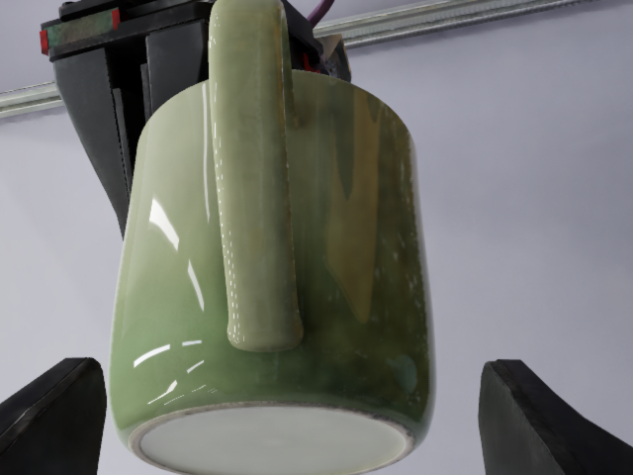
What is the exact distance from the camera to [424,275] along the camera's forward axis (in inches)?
7.20

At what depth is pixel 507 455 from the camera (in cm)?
10.3

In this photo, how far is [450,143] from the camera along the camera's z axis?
2.662 feet

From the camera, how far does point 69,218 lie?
0.91 m

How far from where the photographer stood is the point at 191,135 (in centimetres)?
18.1

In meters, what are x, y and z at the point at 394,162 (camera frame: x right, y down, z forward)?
(0.021, -0.020, 0.188)

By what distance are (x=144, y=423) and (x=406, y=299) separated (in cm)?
6.6

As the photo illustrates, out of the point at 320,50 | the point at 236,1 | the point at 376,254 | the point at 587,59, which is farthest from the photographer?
the point at 587,59

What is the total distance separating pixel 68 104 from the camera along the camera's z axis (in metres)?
0.23

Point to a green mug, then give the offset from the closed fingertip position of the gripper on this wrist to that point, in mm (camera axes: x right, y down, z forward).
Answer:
(308, 200), offset (2, -43, 44)

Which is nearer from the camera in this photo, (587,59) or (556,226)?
(556,226)

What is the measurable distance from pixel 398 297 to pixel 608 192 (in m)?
0.63

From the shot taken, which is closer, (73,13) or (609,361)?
(73,13)

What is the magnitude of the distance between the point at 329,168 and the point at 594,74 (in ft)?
2.42

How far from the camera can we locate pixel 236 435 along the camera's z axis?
171mm

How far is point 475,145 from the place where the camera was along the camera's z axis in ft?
2.63

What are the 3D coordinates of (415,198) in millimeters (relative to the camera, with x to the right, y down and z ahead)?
(28, -11, 196)

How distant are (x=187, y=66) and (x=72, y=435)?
0.443 ft
